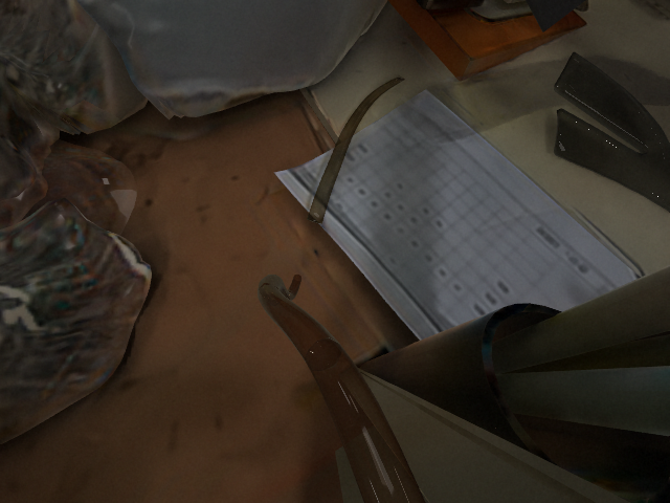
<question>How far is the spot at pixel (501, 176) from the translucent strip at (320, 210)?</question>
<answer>about 0.165 meters</answer>
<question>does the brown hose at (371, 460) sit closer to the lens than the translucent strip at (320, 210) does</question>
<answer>yes</answer>
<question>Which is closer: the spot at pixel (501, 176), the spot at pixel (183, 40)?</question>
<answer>the spot at pixel (183, 40)</answer>
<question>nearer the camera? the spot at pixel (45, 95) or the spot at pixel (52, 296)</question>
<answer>the spot at pixel (52, 296)</answer>
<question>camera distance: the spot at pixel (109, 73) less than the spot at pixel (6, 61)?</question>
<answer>no</answer>
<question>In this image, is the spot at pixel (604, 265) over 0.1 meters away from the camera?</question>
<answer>yes</answer>
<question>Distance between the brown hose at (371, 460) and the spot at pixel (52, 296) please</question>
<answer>about 0.232 meters</answer>
